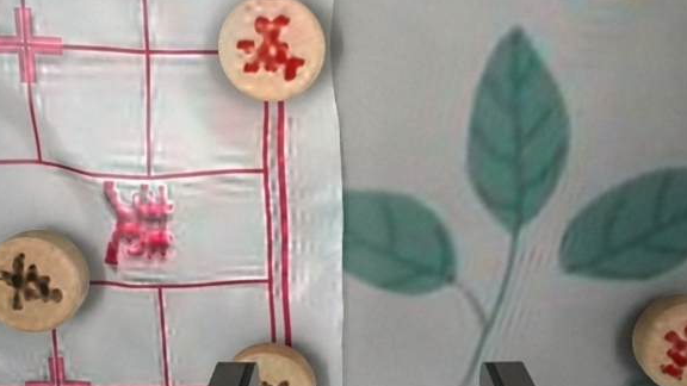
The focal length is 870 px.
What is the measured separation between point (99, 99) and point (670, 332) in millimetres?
154

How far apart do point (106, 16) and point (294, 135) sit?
2.09 inches

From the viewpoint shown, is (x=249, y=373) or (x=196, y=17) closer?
(x=249, y=373)

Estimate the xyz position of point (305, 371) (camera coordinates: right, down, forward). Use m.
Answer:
(-0.010, 0.045, 0.219)

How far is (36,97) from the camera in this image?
212mm

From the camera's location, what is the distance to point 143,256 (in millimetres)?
220

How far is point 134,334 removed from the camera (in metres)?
0.23

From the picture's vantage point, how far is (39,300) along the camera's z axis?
0.698 ft

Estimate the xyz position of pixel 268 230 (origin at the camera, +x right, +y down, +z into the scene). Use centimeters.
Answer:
(-1.9, 0.9, 21.8)

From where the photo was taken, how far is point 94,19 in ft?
0.69

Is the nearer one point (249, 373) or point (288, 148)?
point (249, 373)

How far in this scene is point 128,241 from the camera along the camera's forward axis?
0.22 m

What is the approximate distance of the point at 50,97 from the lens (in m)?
0.21

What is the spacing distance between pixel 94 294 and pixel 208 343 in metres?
0.03

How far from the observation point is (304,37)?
20.0 centimetres

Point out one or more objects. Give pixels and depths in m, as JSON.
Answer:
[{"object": "wooden chess piece red soldier", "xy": [274, 44], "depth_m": 0.201}, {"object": "wooden xiangqi disc", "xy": [35, 263], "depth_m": 0.211}]

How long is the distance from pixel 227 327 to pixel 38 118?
0.07m

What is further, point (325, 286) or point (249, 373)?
point (325, 286)
